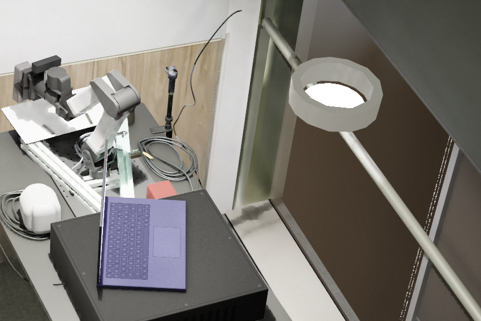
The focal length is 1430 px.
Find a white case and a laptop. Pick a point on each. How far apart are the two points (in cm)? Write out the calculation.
White case: at (45, 213), depth ≈ 407.0 cm
Laptop: at (153, 239), depth ≈ 399.4 cm
Offset in the image plane ≈ 32.3 cm
Depth offset = 407.0 - 399.4 = 7.6 cm
Straight-line distance = sqrt(offset in the image plane^2 + depth offset^2) = sqrt(32.3^2 + 7.6^2) = 33.2 cm
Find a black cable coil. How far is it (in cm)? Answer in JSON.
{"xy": [5, 217], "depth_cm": 416.8}
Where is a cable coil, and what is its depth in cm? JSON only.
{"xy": [155, 167], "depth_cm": 442.4}
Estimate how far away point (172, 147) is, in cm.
451.1
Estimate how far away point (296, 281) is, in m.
5.491
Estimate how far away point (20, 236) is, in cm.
413.6
